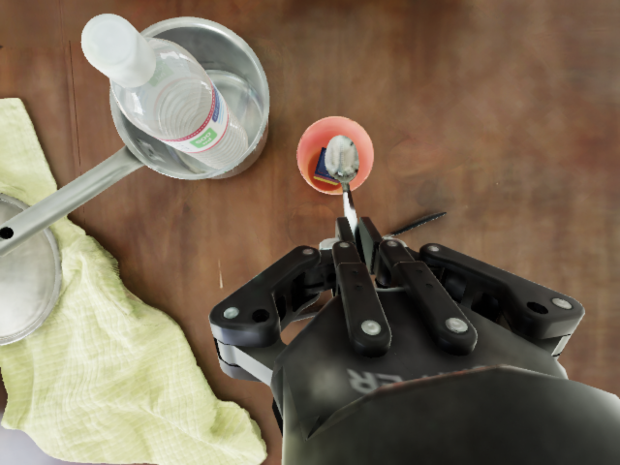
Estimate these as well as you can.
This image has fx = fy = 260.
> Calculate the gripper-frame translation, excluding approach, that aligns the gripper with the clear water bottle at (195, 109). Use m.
Left: 0.105 m, then up: 0.072 m
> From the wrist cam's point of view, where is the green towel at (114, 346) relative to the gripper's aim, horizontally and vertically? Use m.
Left: 0.264 m, then down: 0.190 m
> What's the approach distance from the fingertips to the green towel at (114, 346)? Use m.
~0.075 m
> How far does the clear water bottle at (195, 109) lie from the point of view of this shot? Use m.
~0.179 m
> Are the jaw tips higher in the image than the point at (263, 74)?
No
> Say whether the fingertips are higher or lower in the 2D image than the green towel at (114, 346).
Higher
